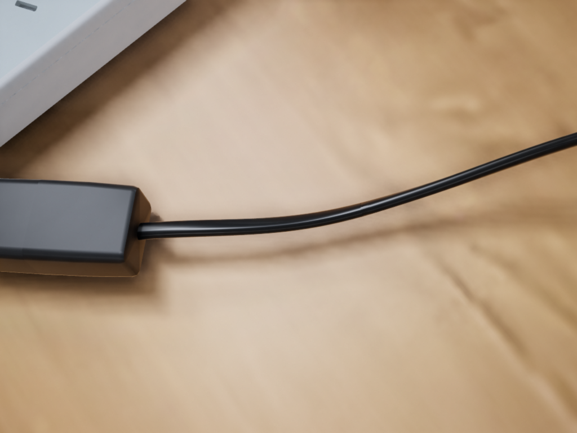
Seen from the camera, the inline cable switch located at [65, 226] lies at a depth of 30 cm.
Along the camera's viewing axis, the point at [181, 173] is 32 cm out.
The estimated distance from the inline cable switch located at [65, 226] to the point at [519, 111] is 14 cm.
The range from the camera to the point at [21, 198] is 30 cm.
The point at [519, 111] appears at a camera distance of 31 cm.
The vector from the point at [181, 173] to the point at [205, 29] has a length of 5 cm.
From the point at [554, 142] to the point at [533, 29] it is 6 cm.
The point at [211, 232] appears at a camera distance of 30 cm.
